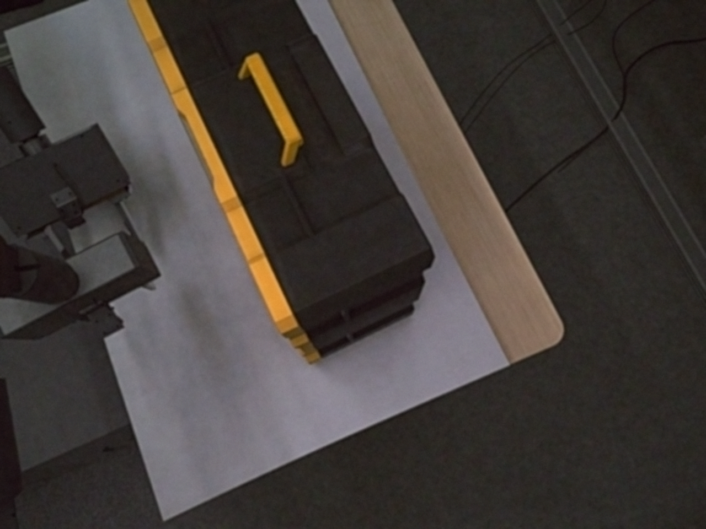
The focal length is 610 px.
The range from the camera to the spot at x=370, y=301 is 0.639 m.
The range offset of the spot at x=416, y=139 beyond the spot at x=53, y=282 is 0.380 m.
Relative to the camera, the spot at x=613, y=265 sits at a depth of 1.525 m.
Between the spot at x=427, y=301 and the spot at x=368, y=487, the more distant from the lens is the spot at x=368, y=487.
The z-distance from the camera to the spot at x=557, y=183 is 1.585 m.
